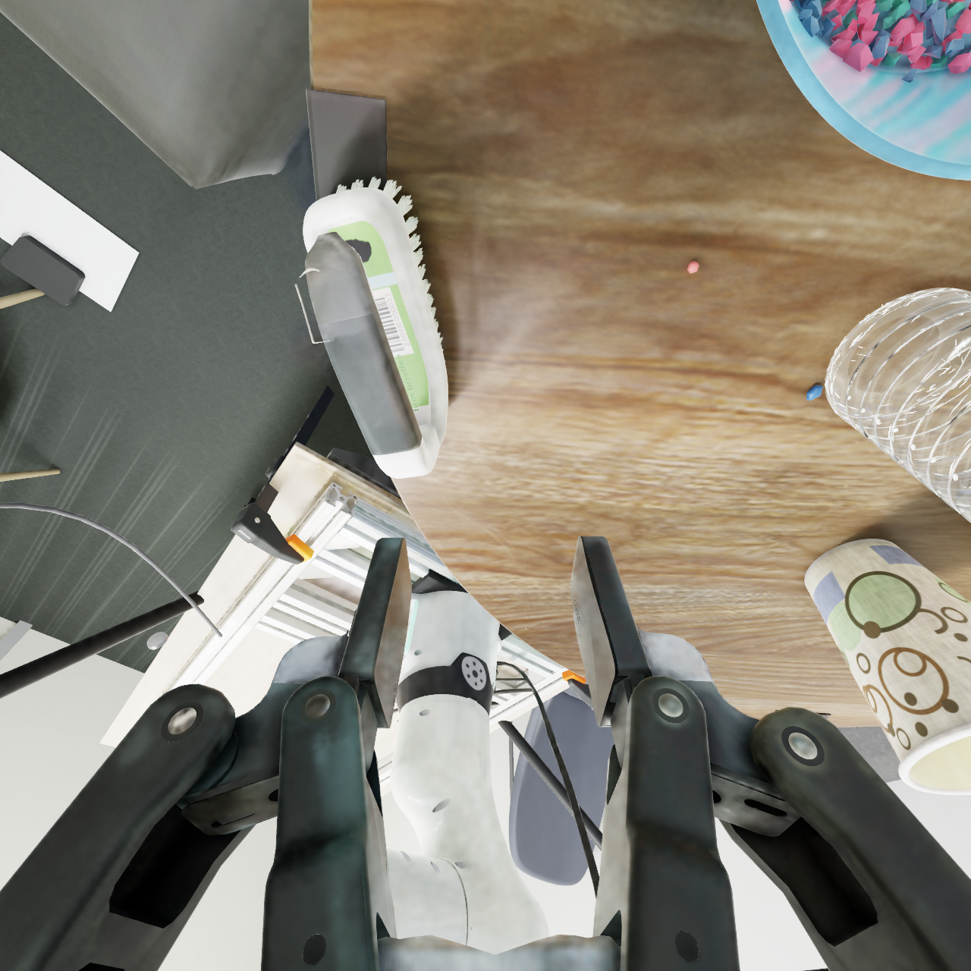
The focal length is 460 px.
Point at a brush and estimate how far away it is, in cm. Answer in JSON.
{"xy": [353, 268], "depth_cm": 13.4}
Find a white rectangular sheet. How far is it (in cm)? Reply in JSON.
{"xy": [99, 252], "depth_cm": 112.8}
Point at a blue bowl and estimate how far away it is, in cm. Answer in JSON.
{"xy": [877, 101], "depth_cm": 12.5}
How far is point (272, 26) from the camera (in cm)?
65.4
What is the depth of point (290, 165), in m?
1.018
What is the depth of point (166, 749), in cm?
6.8
